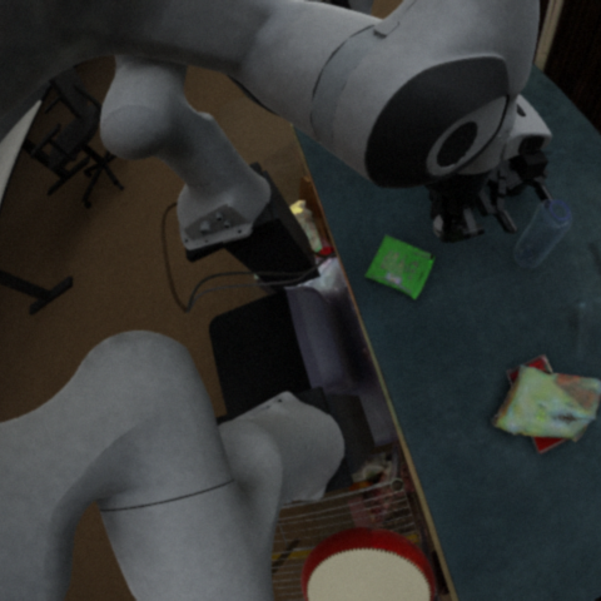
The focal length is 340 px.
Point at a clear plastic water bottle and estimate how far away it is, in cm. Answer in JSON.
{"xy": [527, 248], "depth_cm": 48.0}
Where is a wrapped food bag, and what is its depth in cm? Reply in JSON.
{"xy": [539, 395], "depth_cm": 43.7}
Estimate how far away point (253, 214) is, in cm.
63.1
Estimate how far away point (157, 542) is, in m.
0.140
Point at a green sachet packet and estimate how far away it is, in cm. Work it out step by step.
Pixel: (405, 277)
Edge pixels: (375, 254), (427, 277)
Size in the image = sqrt((427 - 375)**2 + (277 - 254)**2) = 57 px
True size ~ 10.0 cm
Distance from the camera = focal length * true size / size in the image = 340 * 10.0 / 57 = 59.6 cm
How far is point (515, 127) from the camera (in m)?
0.235
